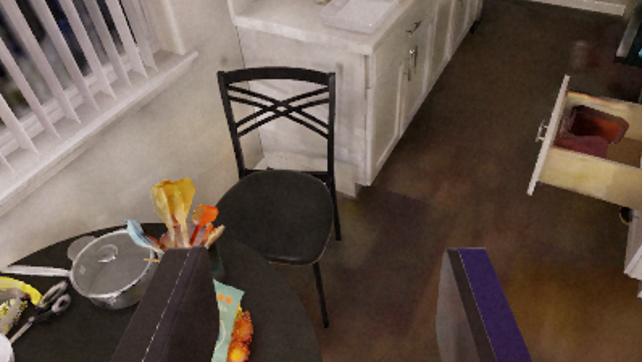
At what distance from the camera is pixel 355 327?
194.4cm

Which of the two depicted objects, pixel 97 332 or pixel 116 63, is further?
pixel 116 63

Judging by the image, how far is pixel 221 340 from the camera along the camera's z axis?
3.593ft

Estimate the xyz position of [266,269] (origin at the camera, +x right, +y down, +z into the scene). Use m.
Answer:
(-0.142, 0.235, 1.296)

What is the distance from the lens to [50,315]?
4.061 ft

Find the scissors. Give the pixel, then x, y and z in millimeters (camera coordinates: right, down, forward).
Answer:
(50, 291), at (-699, 287, 1285)

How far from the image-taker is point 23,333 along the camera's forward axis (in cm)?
122.0

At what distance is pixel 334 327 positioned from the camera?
1952mm

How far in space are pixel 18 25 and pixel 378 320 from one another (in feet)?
5.19

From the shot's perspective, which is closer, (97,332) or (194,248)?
(194,248)

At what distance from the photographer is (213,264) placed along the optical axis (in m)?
1.20

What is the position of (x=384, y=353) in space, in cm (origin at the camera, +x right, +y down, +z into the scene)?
(25.0, 66.4, 186.0)

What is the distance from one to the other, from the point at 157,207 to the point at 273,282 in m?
0.35

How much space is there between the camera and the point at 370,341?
1897 millimetres

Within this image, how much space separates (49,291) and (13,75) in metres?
0.62

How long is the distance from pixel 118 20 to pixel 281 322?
1.13 m

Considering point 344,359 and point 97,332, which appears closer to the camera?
point 97,332

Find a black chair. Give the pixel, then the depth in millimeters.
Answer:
(304, 210), 1778 millimeters

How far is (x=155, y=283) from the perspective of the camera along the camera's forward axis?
0.08 metres

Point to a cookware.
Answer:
(118, 267)
